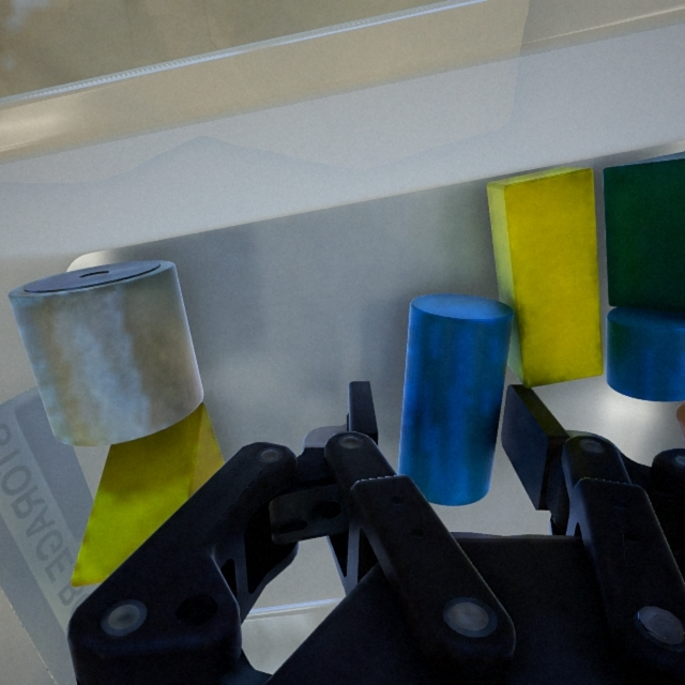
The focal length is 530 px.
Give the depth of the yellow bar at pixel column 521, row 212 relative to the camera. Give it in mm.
~143 mm

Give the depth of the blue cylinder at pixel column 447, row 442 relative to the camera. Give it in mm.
~156 mm

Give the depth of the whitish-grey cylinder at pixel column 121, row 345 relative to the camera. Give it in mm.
~137 mm

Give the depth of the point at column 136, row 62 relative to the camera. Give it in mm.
~129 mm

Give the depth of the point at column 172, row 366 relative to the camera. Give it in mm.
~149 mm

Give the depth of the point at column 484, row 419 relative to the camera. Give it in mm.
~155 mm

